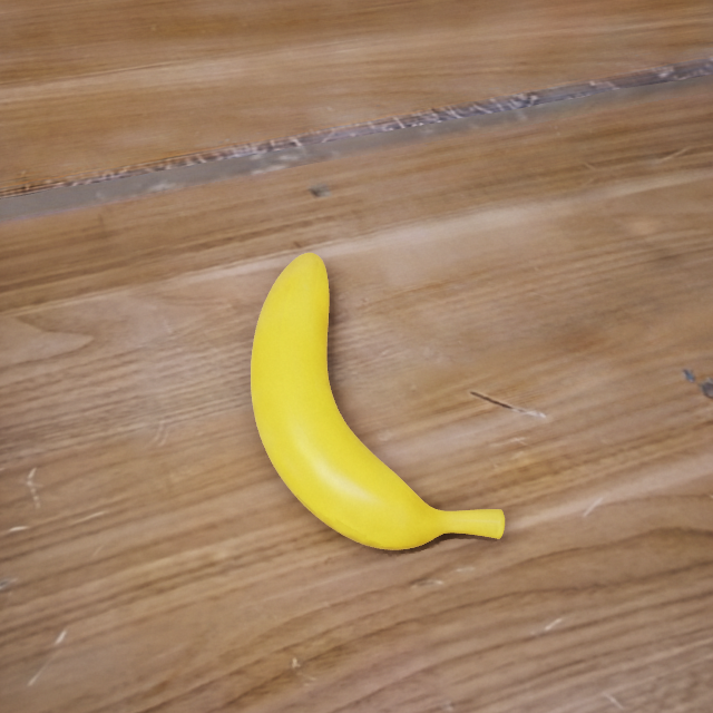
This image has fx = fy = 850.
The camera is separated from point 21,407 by 40 cm.
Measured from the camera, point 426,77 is 56 cm away.
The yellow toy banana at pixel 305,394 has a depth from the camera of 37 cm.
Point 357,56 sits 56 cm from the camera.
